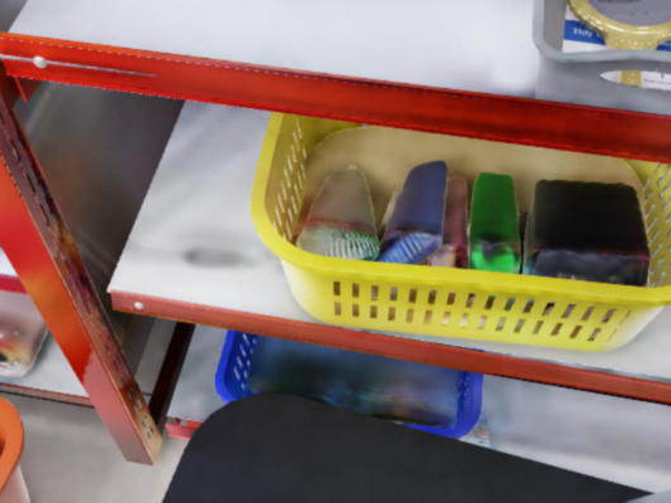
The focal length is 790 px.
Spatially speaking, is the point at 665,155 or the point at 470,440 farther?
the point at 470,440

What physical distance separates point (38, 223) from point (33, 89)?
0.151 metres

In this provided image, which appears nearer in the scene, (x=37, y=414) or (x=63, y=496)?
(x=63, y=496)

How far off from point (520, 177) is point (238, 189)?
0.292 meters

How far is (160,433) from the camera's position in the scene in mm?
1130

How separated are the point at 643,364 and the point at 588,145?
31.5cm

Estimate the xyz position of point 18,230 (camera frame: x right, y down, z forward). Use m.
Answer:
(-0.273, -0.018, 0.680)

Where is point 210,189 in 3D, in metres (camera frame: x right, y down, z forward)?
(-0.132, -0.066, 0.841)

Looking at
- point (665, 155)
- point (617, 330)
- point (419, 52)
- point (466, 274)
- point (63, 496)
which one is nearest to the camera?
point (665, 155)

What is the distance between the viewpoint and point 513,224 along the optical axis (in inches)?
27.09

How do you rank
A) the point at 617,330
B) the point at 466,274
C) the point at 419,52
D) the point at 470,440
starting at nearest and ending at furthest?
the point at 419,52 < the point at 466,274 < the point at 617,330 < the point at 470,440

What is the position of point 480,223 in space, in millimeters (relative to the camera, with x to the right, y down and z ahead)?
(126, -25, 690)

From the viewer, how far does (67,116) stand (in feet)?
2.717

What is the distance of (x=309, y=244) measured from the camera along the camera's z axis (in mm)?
674

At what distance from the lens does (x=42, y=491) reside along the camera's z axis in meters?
1.100

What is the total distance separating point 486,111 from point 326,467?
374 mm

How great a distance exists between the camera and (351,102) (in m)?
0.492

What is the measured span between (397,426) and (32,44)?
1.465 ft

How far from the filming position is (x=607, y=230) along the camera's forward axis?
0.669 metres

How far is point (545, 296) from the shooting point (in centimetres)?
64.0

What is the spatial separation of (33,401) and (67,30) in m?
0.793

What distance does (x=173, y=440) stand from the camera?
1142 millimetres
